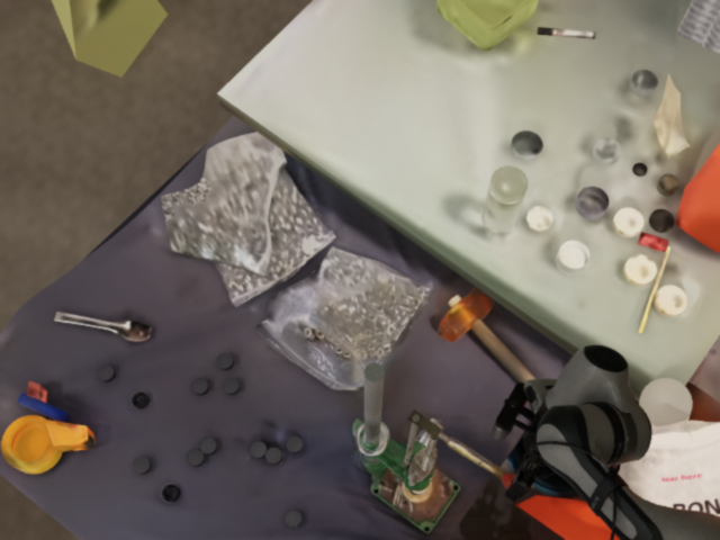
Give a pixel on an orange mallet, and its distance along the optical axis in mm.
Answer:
(457, 326), 2003 mm

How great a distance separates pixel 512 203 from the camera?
1822 millimetres

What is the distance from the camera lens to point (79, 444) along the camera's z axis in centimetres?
192.3

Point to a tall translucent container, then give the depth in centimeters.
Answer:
[507, 205], 183.0 centimeters

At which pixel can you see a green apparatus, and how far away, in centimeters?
(401,464), 175.3 centimeters

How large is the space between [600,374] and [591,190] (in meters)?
0.578

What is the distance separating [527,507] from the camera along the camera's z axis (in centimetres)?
219.8

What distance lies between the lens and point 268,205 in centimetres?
211.6

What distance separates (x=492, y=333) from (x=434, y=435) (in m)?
0.635

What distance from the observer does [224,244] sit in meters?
2.079

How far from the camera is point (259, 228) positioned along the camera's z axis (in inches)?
82.01

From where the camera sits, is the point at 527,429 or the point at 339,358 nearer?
the point at 527,429

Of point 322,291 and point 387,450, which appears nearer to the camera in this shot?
point 387,450

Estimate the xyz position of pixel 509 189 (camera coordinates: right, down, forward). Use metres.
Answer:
(0.276, -0.149, 1.810)

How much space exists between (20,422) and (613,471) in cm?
117.2

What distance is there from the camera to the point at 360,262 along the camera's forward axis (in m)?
2.093

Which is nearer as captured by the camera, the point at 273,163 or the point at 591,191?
the point at 591,191

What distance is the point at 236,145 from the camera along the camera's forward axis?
7.153 feet

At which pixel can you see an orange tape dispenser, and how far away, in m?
(23,437), 1.972 m

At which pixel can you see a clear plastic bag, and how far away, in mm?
[214, 230], 2086 mm

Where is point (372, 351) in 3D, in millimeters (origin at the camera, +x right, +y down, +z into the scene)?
(27, 169, 2026)

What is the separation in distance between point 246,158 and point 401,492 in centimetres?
79.9
